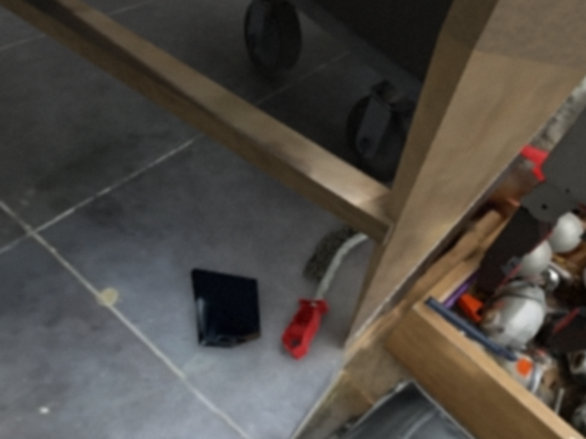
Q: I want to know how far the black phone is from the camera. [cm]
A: 56.9
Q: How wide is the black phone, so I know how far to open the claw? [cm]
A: 7.8
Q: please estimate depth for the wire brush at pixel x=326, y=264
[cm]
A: 61.4
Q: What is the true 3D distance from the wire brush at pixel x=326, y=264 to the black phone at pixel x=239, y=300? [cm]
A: 13.2
